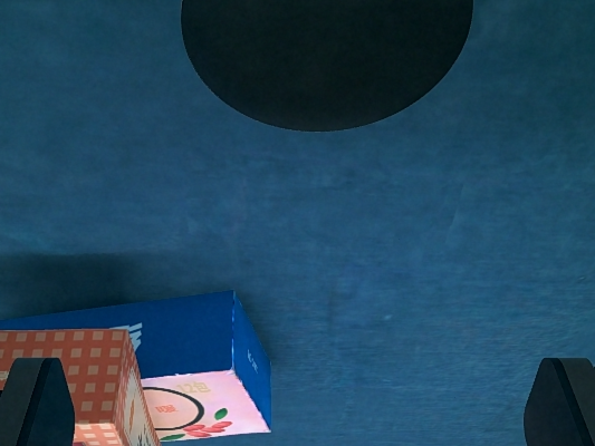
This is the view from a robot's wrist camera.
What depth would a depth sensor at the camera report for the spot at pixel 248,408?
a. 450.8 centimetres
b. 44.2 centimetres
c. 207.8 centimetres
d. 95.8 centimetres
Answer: b
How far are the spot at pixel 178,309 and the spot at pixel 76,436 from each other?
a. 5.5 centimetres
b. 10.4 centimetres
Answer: b
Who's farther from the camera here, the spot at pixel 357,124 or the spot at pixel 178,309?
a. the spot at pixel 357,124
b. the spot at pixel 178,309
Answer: b
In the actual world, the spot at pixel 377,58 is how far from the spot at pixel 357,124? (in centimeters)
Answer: 2.2 centimetres.
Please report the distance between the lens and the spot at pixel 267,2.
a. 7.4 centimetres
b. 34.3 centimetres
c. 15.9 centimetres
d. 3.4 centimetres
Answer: c
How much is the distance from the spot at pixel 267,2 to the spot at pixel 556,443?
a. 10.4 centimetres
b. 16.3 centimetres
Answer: a
